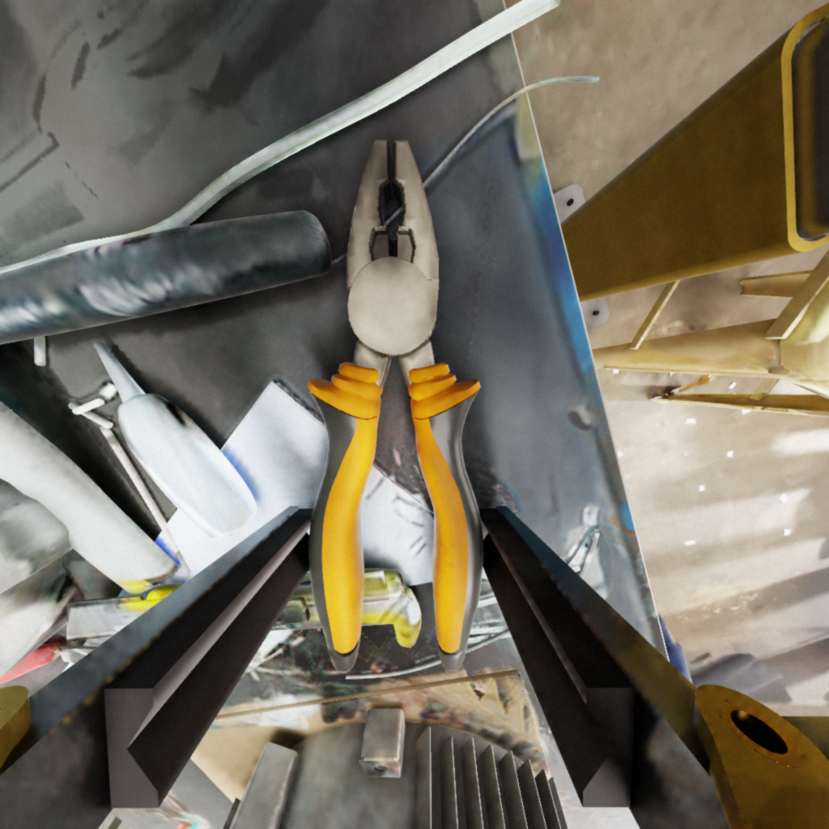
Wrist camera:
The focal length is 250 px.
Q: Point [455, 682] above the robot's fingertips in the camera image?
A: No.
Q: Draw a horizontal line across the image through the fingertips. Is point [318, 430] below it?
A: No.
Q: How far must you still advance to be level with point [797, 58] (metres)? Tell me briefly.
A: Around 0.086 metres to go.
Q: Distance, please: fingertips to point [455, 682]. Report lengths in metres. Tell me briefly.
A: About 0.121 metres.
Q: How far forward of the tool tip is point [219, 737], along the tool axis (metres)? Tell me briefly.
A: Something like 0.056 metres.
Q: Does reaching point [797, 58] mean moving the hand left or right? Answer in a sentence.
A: It's right for point [797, 58].
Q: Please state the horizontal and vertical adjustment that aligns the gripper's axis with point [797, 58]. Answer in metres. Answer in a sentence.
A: Shift 0.286 metres right and 0.305 metres up.
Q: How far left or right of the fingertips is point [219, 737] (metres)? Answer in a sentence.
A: It comes to 0.130 metres left.
